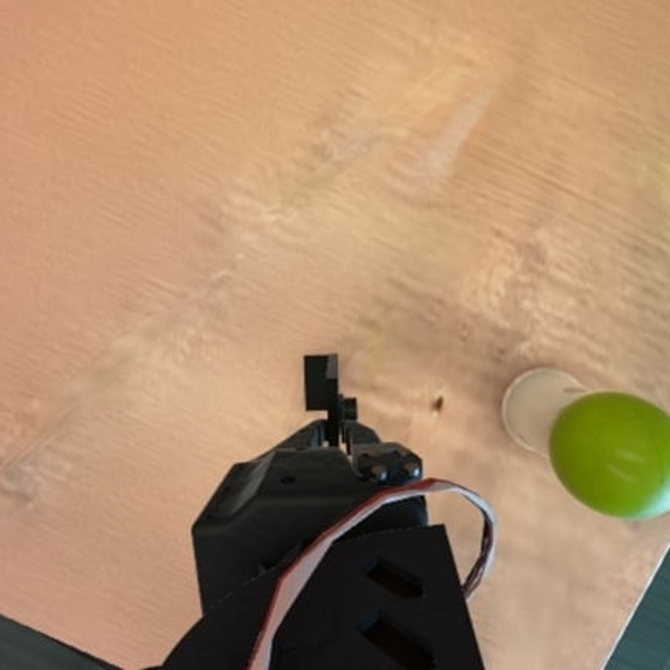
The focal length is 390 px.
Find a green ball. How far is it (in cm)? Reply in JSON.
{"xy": [636, 475], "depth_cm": 16.8}
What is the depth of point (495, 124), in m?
0.269
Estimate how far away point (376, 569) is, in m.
0.089
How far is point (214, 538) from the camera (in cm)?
10.3
